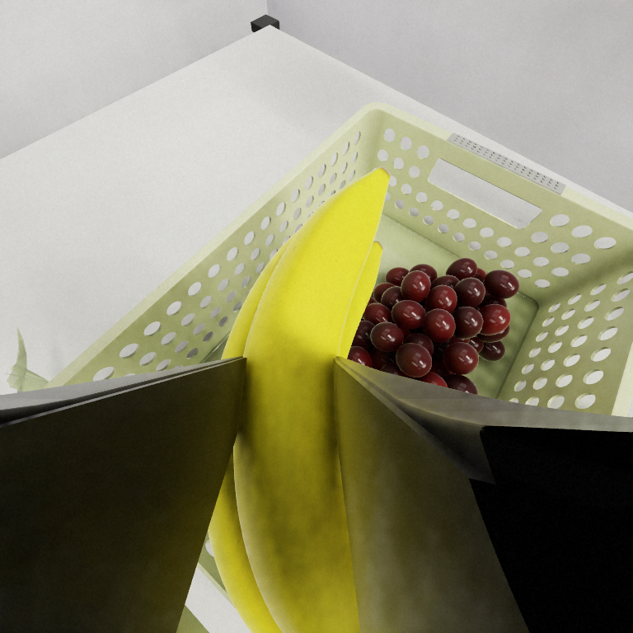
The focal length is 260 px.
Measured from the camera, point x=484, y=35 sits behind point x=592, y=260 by 10.8 centimeters.
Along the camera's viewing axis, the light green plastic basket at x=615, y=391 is 12.0 centimeters out.
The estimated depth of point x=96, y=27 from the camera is 29.4 centimeters.
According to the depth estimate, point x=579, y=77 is 26.4 centimeters from the camera.
